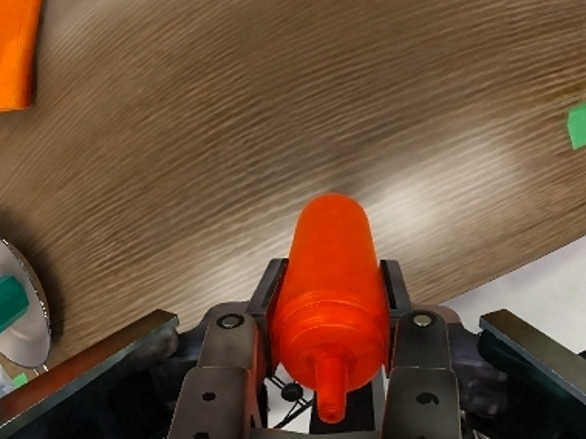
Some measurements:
Q: Compute the depth of the spot at pixel <2, 359> in camera coordinates. Give it in mm. Just the number.
A: 317
Q: Compute the depth of the orange-red sauce bottle @ <337, 249> in camera coordinates. Give it in mm. Just the number.
A: 115
Q: Compute the depth of the orange folded cloth @ <2, 68> in camera coordinates. Give it in mm. Just the number.
A: 199
Q: Compute the depth of the spot at pixel <57, 306> in camera coordinates. Give it in mm. Just the number.
A: 272
Q: Compute the depth of the spot at pixel <241, 411> in camera coordinates. Give it in mm. Just the number.
A: 52
Q: Compute the depth of the spot at pixel <331, 220> in camera coordinates. Give it in mm. Just the number.
A: 140
Q: If you measured straight from the orange-red sauce bottle @ <337, 249> to the orange folded cloth @ <2, 68> with a ruler, what would you get? Give it in mm. Just the number.
A: 267
